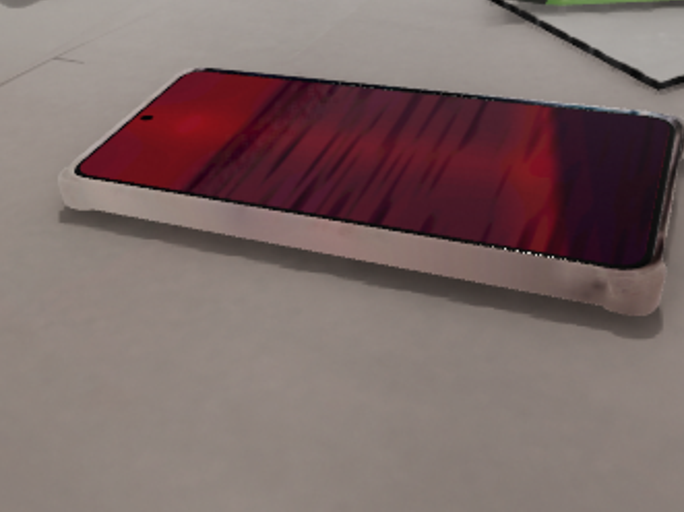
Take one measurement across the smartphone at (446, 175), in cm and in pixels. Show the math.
Actual size ≈ 16.5 cm
Opposite edges: (128, 115), (669, 218)
Apparent size = sqrt((669 - 128)^2 + (218 - 115)^2) = 551 px
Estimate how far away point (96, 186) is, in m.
0.24
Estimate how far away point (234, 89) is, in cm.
28.4
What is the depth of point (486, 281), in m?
0.20
